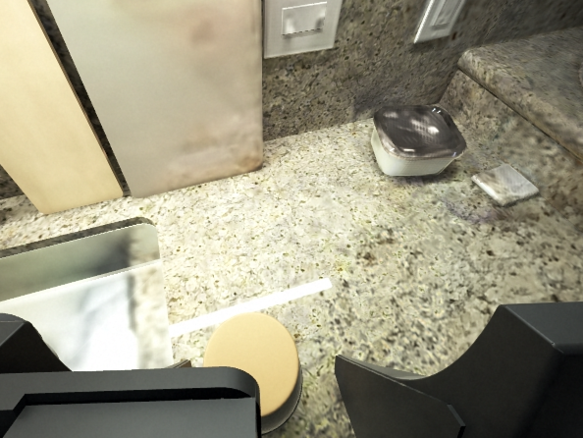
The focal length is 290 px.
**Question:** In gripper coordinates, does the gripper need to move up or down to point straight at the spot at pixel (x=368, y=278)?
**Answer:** The gripper should go down.

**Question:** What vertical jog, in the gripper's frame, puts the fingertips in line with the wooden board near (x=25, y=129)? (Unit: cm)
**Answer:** It's 8.3 cm up.

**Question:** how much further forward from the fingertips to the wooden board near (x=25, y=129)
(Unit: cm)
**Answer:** The wooden board near (x=25, y=129) is 30.1 cm ahead.

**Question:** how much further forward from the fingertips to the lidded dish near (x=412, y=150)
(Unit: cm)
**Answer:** The lidded dish near (x=412, y=150) is 36.2 cm ahead.

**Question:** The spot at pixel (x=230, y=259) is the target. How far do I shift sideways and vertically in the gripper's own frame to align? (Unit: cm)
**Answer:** Move 4.0 cm left and 10.6 cm down.

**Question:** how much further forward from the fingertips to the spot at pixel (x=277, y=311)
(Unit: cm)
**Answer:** The spot at pixel (x=277, y=311) is 20.6 cm ahead.

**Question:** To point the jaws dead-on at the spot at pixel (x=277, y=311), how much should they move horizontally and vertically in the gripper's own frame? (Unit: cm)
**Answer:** You'd move 2.8 cm right and 14.7 cm down.

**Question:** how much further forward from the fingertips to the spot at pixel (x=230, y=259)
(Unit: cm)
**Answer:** The spot at pixel (x=230, y=259) is 27.3 cm ahead.

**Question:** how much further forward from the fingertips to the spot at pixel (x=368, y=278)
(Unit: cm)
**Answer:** The spot at pixel (x=368, y=278) is 24.3 cm ahead.

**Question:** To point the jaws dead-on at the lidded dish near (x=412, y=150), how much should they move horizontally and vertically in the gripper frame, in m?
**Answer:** Shift 0.253 m right and 0.041 m up.

